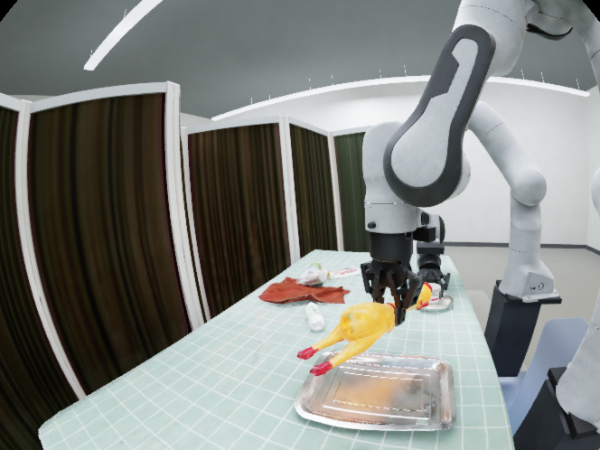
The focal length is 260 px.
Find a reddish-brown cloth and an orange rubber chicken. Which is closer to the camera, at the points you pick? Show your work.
Reddish-brown cloth: pixel (285, 292), depth ≈ 82.4 cm
Orange rubber chicken: pixel (379, 321), depth ≈ 38.1 cm
Compare the depths: 38.1 < 82.4
Closer to the camera: orange rubber chicken
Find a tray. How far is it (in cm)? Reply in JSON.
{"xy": [417, 385], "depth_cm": 36.6}
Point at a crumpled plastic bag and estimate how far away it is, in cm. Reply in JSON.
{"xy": [315, 270], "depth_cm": 87.9}
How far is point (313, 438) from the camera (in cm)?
29.0
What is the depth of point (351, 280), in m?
0.92
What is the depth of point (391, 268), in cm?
41.6
